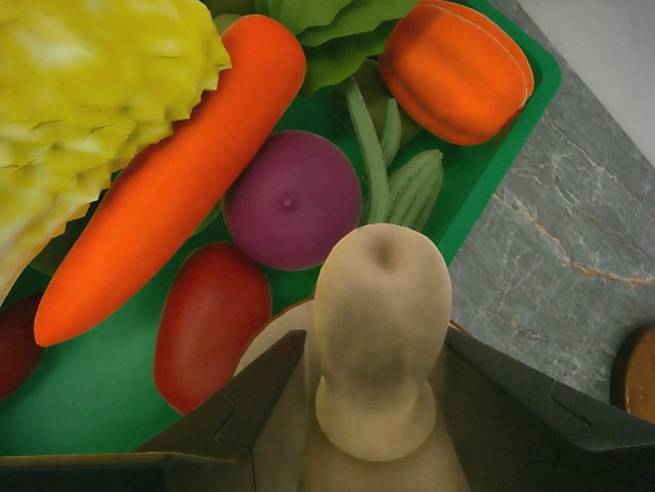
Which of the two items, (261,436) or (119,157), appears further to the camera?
(119,157)

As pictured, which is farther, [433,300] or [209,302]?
[209,302]

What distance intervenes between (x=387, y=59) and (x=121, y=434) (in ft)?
0.722

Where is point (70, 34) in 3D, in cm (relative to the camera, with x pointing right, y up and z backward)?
(-7.2, 5.9, -12.7)

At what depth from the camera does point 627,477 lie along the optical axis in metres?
0.046

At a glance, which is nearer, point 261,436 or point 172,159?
point 261,436

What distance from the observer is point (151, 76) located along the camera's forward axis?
0.466 ft

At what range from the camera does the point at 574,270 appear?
297mm

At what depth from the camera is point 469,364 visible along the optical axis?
8.2 cm

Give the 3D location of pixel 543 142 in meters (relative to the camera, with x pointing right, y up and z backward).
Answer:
(0.151, 0.072, -0.316)

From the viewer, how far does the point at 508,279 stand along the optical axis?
0.283 metres

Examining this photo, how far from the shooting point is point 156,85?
5.64 inches

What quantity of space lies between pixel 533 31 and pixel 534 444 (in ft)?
1.171

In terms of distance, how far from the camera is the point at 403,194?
0.698ft

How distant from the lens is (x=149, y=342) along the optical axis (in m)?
0.222

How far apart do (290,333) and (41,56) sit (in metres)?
0.104

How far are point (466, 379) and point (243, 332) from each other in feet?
0.397
